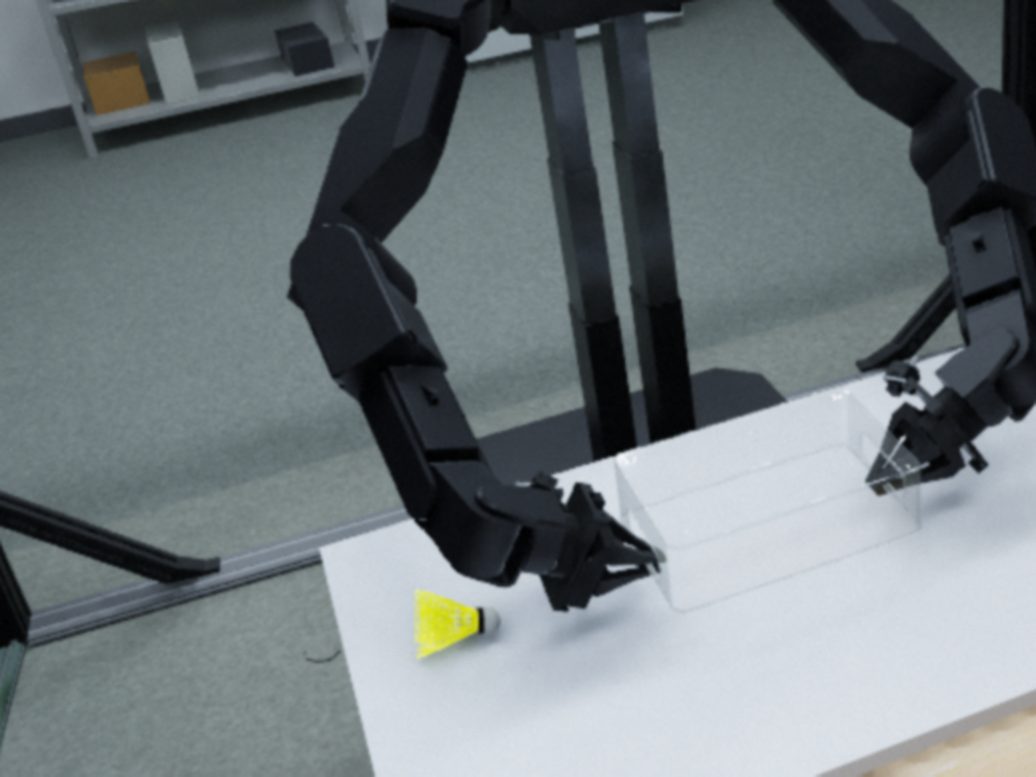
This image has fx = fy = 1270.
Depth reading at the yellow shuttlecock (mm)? 1189 mm
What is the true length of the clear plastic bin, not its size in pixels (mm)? 256 mm
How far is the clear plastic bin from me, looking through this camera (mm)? 1148 mm
